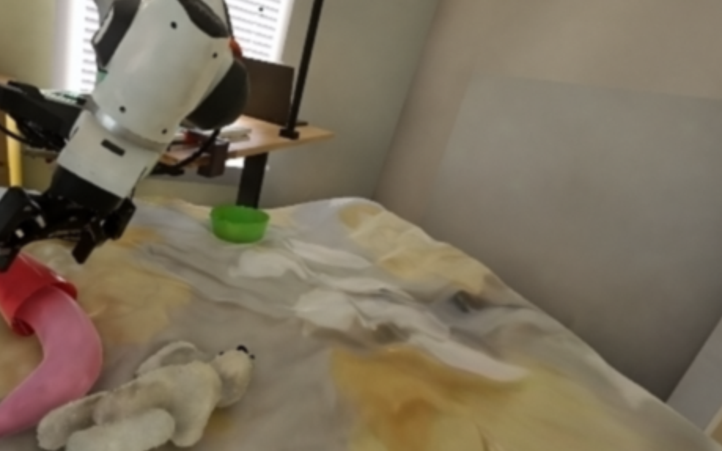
Determine the distance from the surface at 598,183 to the surface at 702,423. Use inches. Tell me briefly.
It's about 34 in.
Does the camera see the cream plush bear seen at 128,410 from a shorter distance than the surface at 538,249?
yep
Say which is nearer to the lens: the surface at 540,432 or the surface at 574,162. Tell me briefly.
The surface at 540,432 is closer to the camera.
